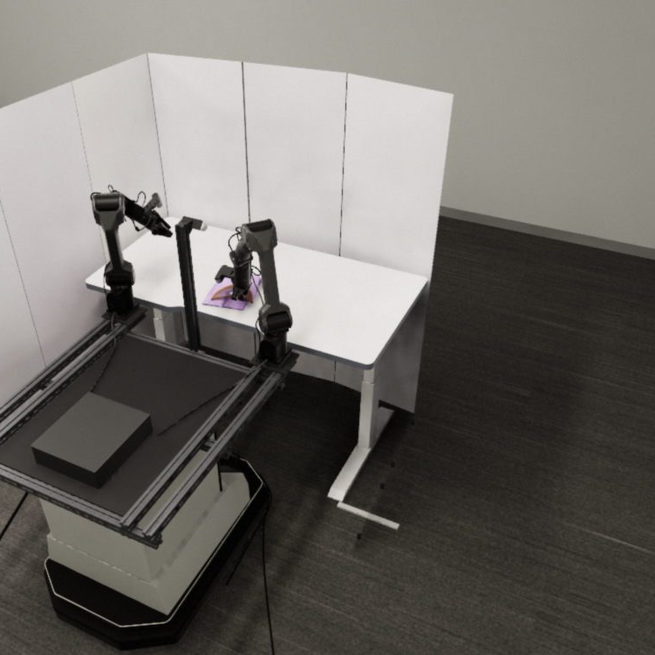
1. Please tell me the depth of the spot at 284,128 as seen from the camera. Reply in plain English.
2.86 m.
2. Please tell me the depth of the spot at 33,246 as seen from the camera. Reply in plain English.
2.67 m.
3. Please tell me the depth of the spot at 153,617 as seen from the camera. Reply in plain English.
2.32 m.
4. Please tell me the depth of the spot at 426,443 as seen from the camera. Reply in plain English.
3.19 m.
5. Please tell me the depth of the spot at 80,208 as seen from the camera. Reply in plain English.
2.82 m.
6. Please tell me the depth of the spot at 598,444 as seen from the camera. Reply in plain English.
3.21 m.
